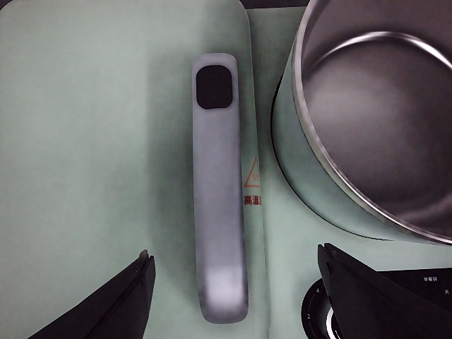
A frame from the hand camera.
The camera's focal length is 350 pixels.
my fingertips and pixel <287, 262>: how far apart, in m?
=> About 0.110 m from pixel <287, 262>.
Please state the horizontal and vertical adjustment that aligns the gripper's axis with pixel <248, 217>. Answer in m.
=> Aligning the claw with pixel <248, 217> in the gripper's frame takes 0.010 m right and 0.016 m down.
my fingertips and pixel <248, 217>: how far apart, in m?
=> About 0.073 m from pixel <248, 217>.
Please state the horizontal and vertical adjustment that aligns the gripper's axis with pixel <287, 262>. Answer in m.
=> It's 0.037 m right and 0.057 m down in the gripper's frame.
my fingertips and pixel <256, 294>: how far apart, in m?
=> About 0.075 m from pixel <256, 294>.
